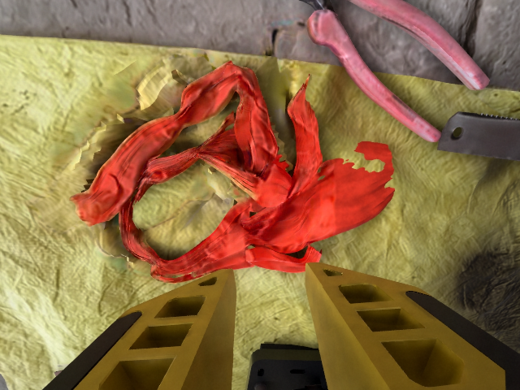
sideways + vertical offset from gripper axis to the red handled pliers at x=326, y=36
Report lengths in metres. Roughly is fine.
Just 0.04 meters to the right and 0.10 meters up.
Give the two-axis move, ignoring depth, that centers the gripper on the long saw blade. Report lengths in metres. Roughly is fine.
Shift 0.17 meters to the right and 0.03 meters up.
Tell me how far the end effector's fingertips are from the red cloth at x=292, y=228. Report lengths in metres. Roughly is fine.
roughly 0.09 meters
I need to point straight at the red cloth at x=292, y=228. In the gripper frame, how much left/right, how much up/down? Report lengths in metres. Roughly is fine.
The alignment correction needed for the red cloth at x=292, y=228 in the gripper's own frame is 0.02 meters to the right and 0.03 meters down.
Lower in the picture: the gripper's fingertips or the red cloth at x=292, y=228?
In the picture, the gripper's fingertips appear lower than the red cloth at x=292, y=228.
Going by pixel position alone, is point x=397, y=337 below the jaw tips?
Yes.
